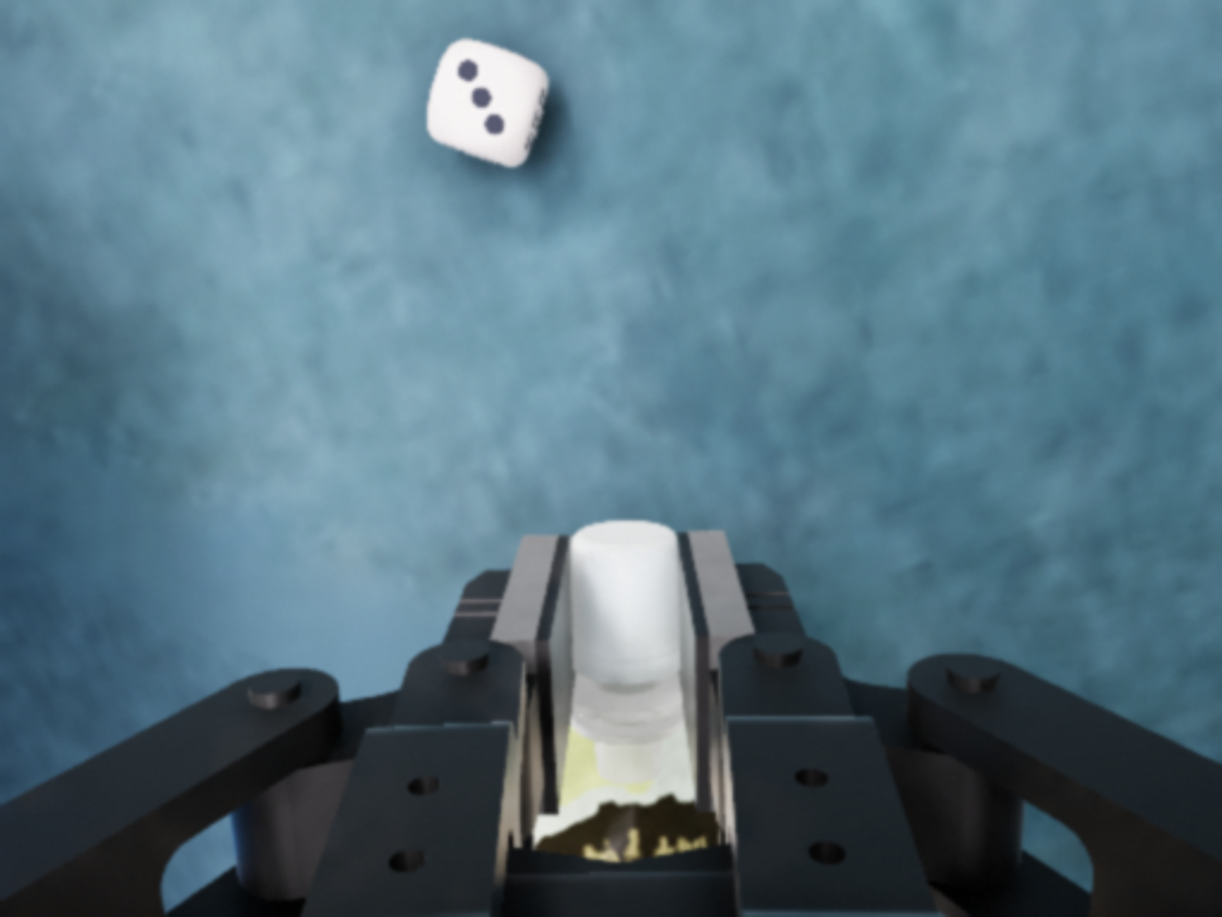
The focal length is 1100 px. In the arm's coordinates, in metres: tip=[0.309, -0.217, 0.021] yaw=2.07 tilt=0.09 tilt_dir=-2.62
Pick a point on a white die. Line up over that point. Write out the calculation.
White die: at (461, 115)
Going straight down, the gripper lands at: (625, 601)
Gap right in the image ~ -0.026 m
Gap up in the image ~ 0.073 m
Image right, in the arm's axes = (cos(yaw), sin(yaw)) = (cos(2.07), sin(2.07)) = (-0.479, 0.878)
Image up, in the arm's axes = (-sin(yaw), cos(yaw)) = (-0.878, -0.479)
Move = gap right * image right + gap up * image up = -0.026 * (-0.479, 0.878) + 0.073 * (-0.878, -0.479) = (-0.052, -0.058) m
New position = tip + move = (0.309, -0.217) + (-0.052, -0.058) = (0.257, -0.275) m
Length of the move = sqrt((-0.052)**2 + (-0.058)**2) = 0.078 m
Lined up before the move (within 0.02 m)? 0.078 >= 0.02, so no
